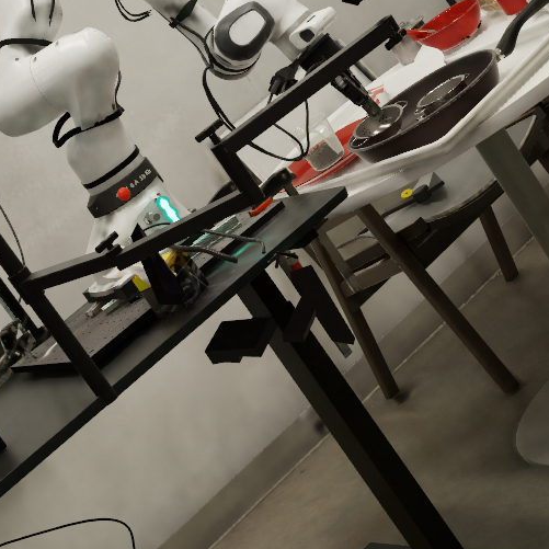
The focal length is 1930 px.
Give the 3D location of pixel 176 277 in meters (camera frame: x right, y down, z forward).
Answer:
(-0.152, 0.005, 3.006)

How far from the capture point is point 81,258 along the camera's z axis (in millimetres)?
2704

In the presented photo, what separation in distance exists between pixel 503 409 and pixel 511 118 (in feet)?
3.383

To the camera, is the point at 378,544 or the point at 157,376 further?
the point at 157,376

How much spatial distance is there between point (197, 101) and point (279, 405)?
0.748 metres

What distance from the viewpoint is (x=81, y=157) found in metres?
3.202

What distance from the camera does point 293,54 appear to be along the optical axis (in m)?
3.433

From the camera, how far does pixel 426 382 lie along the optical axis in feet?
14.939

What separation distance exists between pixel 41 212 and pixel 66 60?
3.962ft

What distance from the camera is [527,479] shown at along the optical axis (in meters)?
3.752

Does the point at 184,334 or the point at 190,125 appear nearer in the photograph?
the point at 184,334

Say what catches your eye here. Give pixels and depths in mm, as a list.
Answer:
- white tray [359,170]: 3364 mm
- red bowl [449,38]: 3889 mm
- steel colander [390,128]: 3387 mm

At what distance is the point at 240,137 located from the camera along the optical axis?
8.089 feet

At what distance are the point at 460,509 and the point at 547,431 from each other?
0.236m

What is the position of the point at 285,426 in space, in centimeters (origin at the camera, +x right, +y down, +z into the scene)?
(2.6, 36.3, 458.9)

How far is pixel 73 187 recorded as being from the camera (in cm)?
436.4

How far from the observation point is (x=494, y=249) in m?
4.777

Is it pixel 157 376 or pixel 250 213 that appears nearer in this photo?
pixel 250 213
